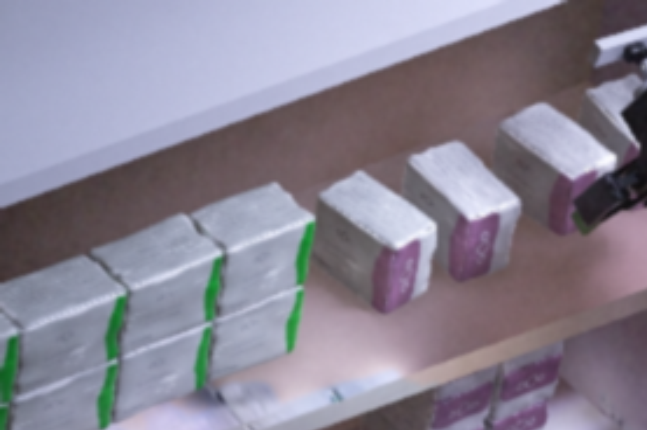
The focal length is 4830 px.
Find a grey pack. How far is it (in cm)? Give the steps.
Pixel: (54, 302)
Opposite edges: (43, 268), (79, 371)
Apparent size = sqrt((79 - 43)**2 + (371 - 268)**2) = 109 px
Physical size ~ 9.1 cm
Depth = focal length * physical size / apparent size = 4830 * 9.1 / 109 = 403.2 cm
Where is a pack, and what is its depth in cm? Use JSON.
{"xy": [540, 375], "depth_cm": 458.9}
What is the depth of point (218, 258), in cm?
403.0
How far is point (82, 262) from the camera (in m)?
3.990
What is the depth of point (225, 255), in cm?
403.9
